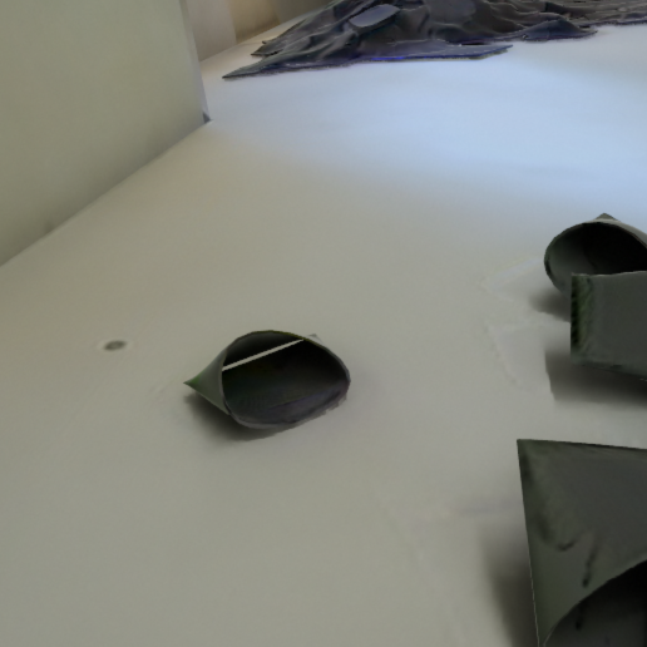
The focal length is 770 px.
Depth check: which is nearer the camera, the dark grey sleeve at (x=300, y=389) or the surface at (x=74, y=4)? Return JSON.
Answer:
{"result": "dark grey sleeve at (x=300, y=389)"}
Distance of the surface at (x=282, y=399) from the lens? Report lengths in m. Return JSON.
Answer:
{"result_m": 0.210}
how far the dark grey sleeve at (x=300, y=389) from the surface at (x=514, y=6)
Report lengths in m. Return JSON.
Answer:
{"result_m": 0.859}
